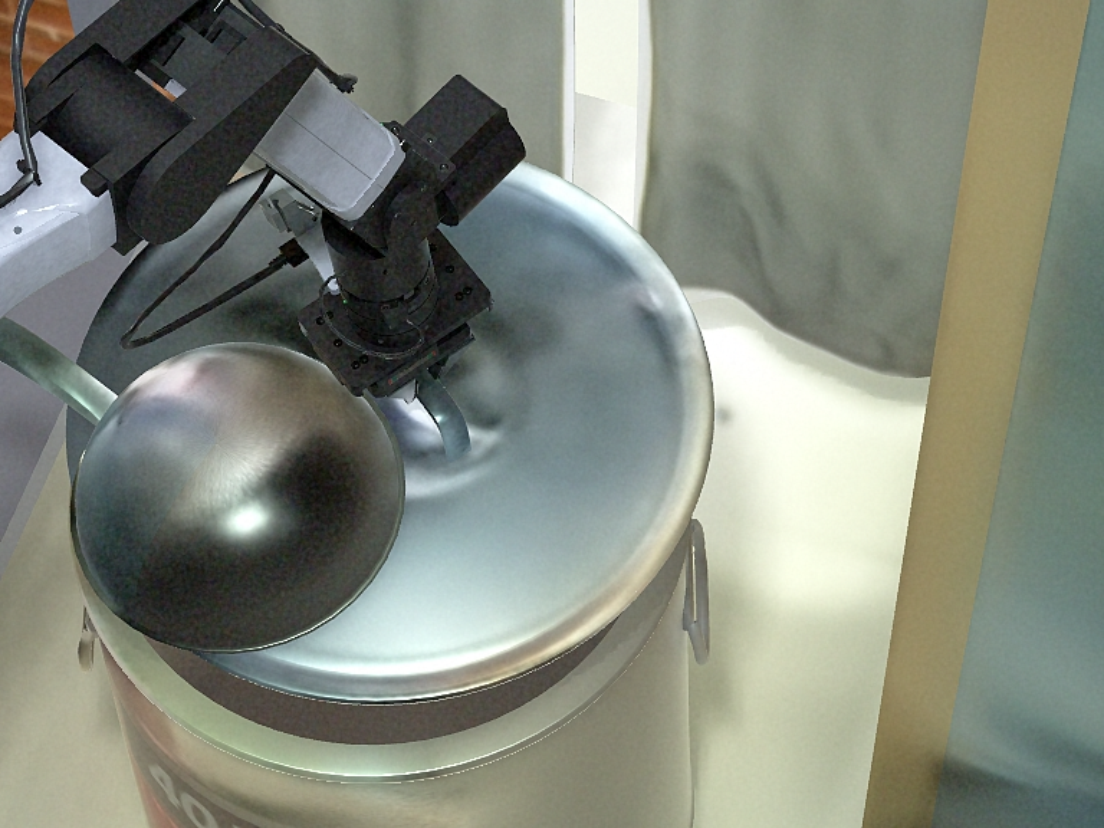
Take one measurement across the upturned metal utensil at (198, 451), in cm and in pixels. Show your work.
Actual size ≈ 18.6 cm
Edges: (178, 648), (209, 345)
Apparent size = √((209 - 178)² + (648 - 345)²) = 305 px
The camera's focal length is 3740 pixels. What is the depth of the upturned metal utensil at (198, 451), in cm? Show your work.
Depth = focal length · actual size / apparent size = 3740 · 18.6 / 305 = 228.1 cm
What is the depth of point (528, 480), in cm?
230.1
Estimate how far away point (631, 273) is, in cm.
238.6
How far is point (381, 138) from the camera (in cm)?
202.1
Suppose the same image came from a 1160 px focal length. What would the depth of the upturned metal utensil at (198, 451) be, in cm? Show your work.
Depth = focal length · actual size / apparent size = 1160 · 18.6 / 305 = 70.7 cm
